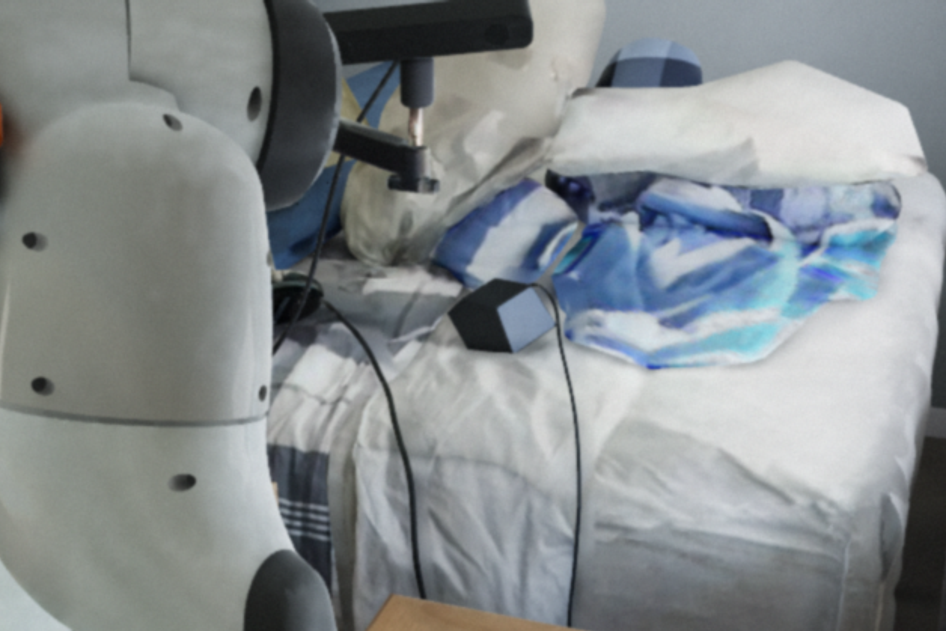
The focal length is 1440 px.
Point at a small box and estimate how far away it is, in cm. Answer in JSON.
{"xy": [482, 318], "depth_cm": 167.2}
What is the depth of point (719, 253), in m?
1.899
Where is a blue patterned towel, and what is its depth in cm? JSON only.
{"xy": [696, 323], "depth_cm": 171.9}
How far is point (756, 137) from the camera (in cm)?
172.4
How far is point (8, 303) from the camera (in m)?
0.515
